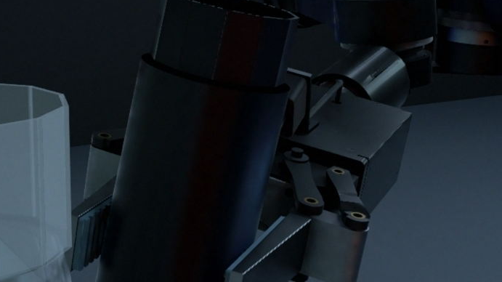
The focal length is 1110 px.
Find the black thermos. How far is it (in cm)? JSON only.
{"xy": [203, 37], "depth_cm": 39.4}
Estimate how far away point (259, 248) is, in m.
0.417
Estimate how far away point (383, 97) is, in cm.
63.2
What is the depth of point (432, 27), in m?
0.704
